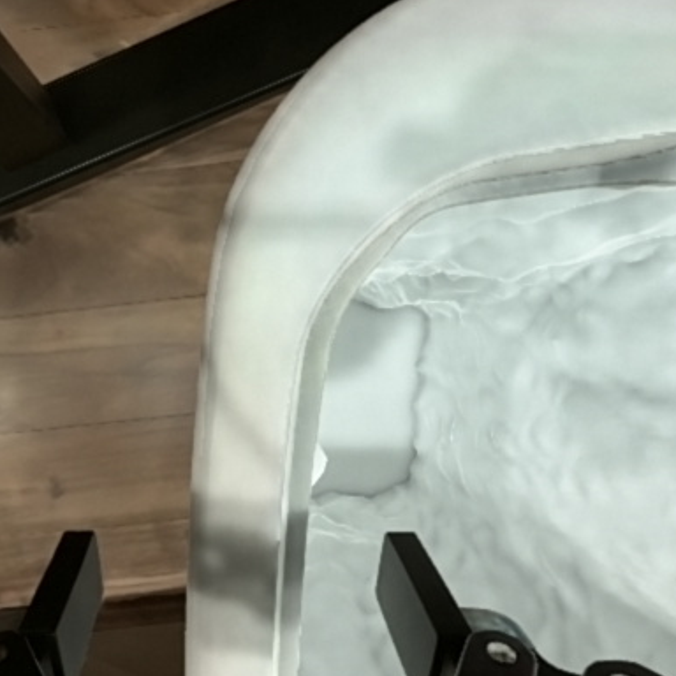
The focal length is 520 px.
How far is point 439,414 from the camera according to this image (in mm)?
673

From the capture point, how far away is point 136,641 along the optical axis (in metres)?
0.548

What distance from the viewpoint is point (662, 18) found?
5.58 inches

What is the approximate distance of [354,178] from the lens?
0.426ft

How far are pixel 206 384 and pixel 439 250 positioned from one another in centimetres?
24.6

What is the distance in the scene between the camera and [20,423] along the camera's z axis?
2.040 feet

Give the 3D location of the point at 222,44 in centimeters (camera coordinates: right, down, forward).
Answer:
(-12.9, -28.0, 59.0)

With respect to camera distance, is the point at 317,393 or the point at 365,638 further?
the point at 365,638

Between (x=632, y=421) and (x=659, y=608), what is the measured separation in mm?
123

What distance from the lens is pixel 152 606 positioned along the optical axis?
66.6 cm

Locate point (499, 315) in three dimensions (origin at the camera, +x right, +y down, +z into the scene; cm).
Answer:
(13.7, -0.9, 54.6)

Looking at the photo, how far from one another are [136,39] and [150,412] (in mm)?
431

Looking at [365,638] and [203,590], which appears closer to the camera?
[203,590]

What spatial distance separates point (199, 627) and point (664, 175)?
16.0 cm

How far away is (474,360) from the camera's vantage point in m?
0.605

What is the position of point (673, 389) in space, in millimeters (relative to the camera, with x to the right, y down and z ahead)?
(198, 42, 378)

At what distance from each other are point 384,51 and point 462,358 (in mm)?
517

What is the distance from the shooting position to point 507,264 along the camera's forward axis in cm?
38.7

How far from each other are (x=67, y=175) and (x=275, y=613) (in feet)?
1.852

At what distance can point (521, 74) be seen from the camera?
0.136m
